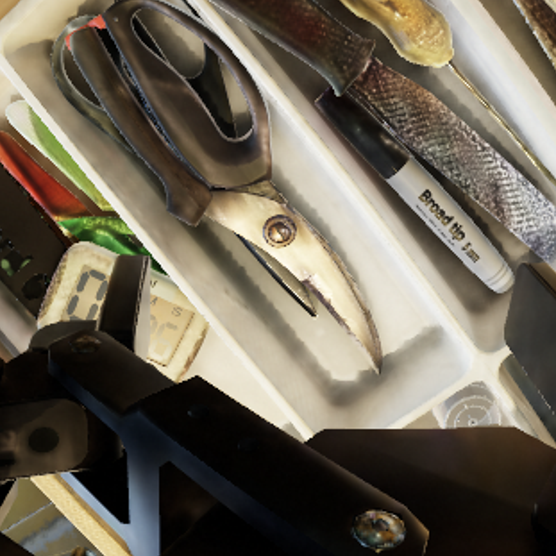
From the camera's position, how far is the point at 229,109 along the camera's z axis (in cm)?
34.3

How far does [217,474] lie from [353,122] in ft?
0.900

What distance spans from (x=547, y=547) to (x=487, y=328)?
0.292 metres

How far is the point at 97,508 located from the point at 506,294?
301mm

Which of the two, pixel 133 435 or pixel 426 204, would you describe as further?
pixel 426 204

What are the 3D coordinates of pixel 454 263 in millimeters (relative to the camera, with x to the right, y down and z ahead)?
(94, -7, 369)

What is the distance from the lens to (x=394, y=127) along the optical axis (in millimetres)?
323

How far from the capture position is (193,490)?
0.319ft

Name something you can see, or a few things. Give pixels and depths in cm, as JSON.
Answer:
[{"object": "marker pen", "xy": [467, 233], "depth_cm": 34.7}, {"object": "scissors", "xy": [186, 165], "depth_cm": 33.6}]

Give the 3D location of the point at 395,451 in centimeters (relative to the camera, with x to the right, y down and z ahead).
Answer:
(1.6, 2.4, 9.3)

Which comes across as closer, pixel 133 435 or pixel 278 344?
pixel 133 435

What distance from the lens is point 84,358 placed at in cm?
10.5

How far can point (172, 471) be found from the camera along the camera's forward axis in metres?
0.092

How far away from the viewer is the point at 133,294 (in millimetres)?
130

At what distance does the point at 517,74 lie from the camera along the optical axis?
0.297 m

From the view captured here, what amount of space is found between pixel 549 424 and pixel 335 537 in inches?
14.01

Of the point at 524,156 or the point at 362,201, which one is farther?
the point at 524,156

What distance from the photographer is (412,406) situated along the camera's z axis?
0.349 m
